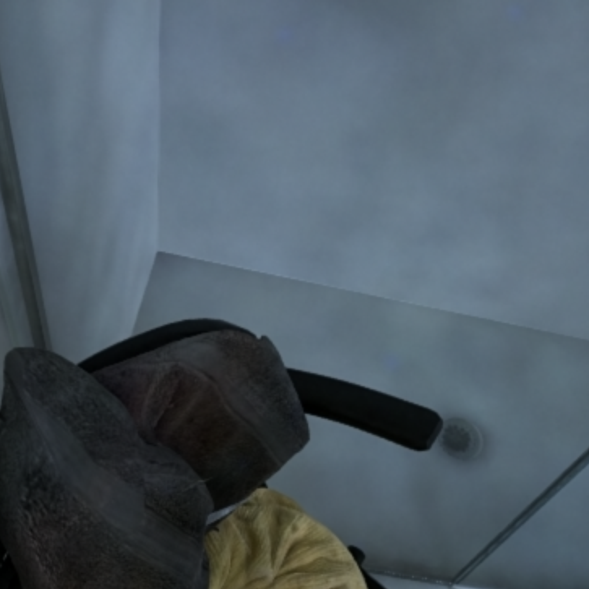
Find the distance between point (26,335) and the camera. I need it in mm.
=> 953 mm.
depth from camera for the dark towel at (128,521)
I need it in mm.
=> 659 mm.
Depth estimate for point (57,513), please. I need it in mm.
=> 609 mm.
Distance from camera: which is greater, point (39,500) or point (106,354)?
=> Point (106,354).
